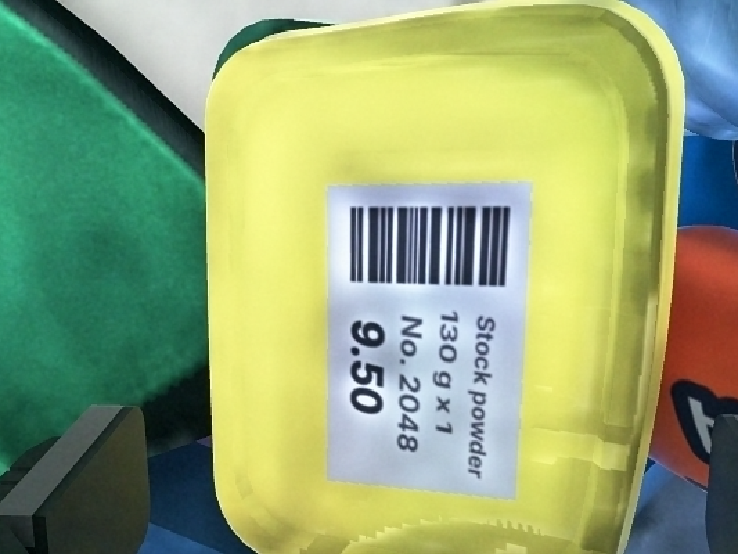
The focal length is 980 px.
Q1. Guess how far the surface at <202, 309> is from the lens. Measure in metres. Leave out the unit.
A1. 0.194

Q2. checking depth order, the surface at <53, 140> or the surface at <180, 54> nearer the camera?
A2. surface at <53, 140>

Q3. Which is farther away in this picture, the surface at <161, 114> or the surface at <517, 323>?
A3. surface at <161, 114>

